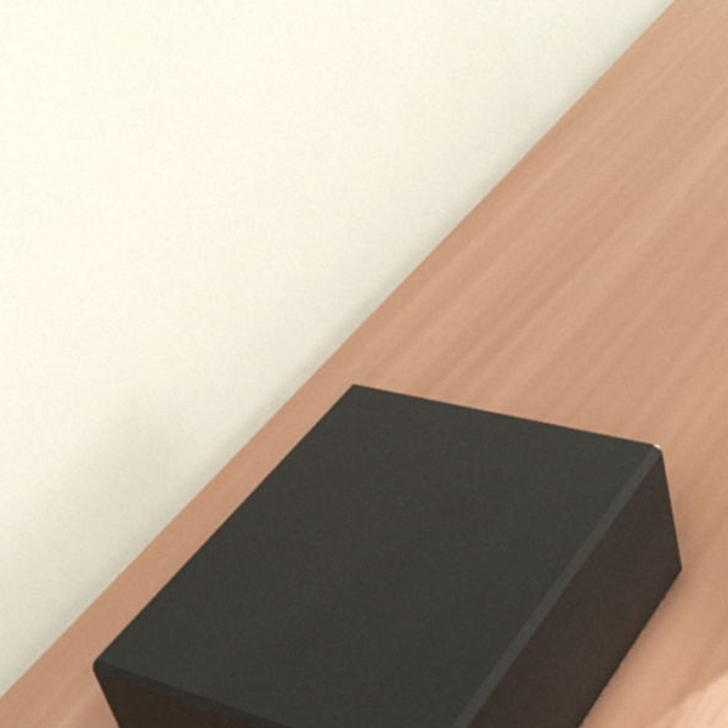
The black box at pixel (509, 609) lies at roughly three hundred ninety-eight millimetres from the camera.
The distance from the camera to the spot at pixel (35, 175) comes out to four hundred seventy-seven millimetres.
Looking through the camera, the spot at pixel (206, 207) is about five hundred thirty-eight millimetres away.
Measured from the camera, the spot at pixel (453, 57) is six hundred thirty-nine millimetres away.
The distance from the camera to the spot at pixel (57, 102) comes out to four hundred eighty millimetres.
